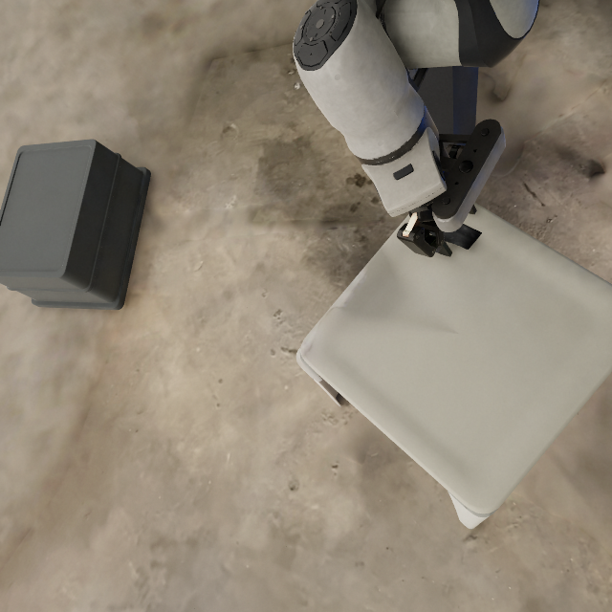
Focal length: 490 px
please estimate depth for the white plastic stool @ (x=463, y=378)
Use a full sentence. The scene depth at the white plastic stool @ (x=463, y=378) is 63.2 cm.
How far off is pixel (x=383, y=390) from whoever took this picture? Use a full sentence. Pixel (x=383, y=390) appears at a camera distance of 65.7 cm.
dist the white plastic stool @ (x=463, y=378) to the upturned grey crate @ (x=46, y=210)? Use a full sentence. The segment joining the white plastic stool @ (x=463, y=378) and the upturned grey crate @ (x=46, y=210) has a length of 110.5 cm.
